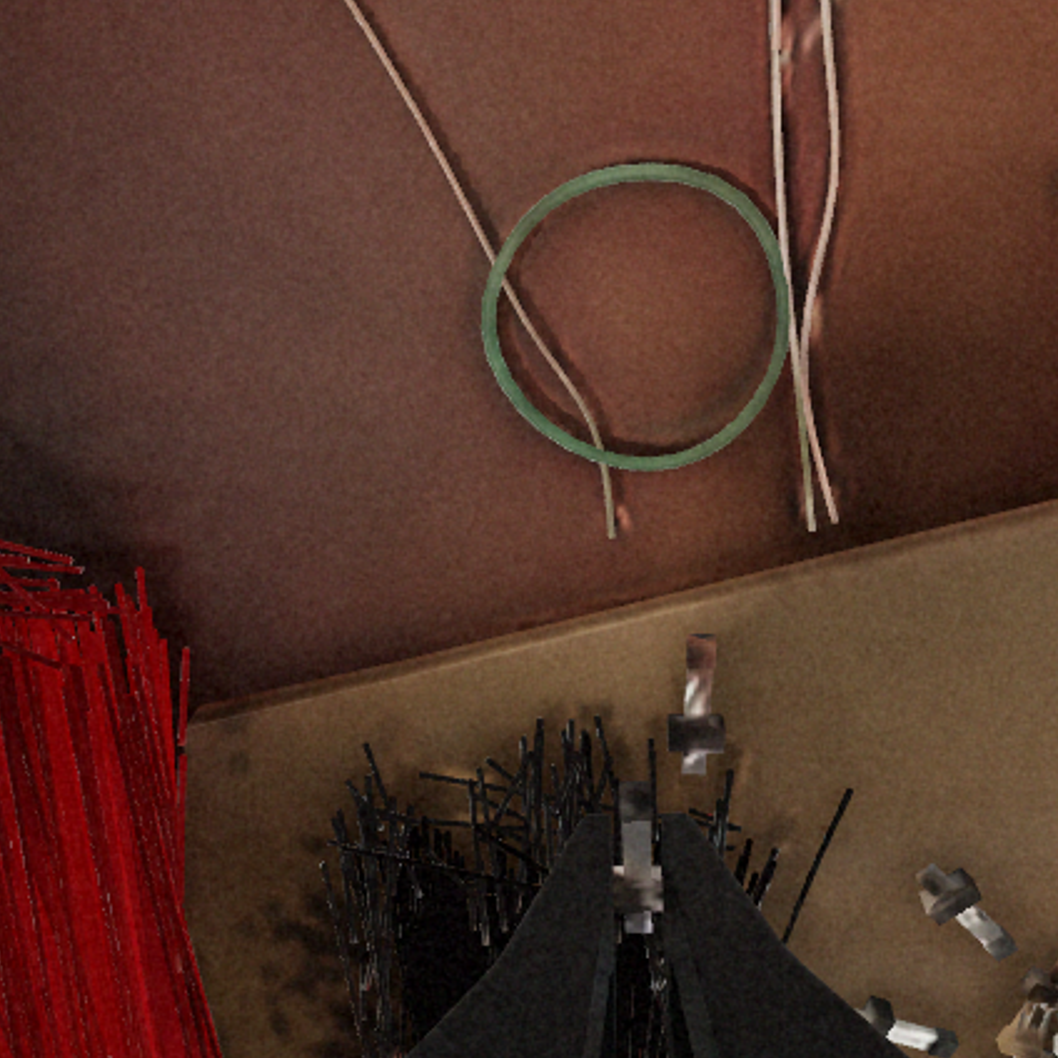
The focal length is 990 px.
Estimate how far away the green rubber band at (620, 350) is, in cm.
10.5
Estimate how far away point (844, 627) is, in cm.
12.2
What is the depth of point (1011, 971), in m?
0.149
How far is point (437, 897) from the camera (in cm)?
13.8
